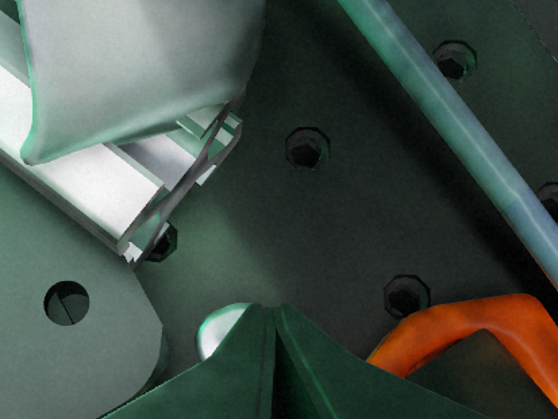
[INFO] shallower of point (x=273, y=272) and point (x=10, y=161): Point (x=10, y=161)
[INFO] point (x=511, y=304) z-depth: 154 millimeters
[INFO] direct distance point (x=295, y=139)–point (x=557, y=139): 37 millimeters
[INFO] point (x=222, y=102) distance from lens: 143 millimeters
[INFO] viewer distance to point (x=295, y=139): 170 millimeters
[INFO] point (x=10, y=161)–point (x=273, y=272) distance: 41 millimeters
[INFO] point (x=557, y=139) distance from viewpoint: 171 millimeters
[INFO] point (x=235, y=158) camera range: 168 millimeters
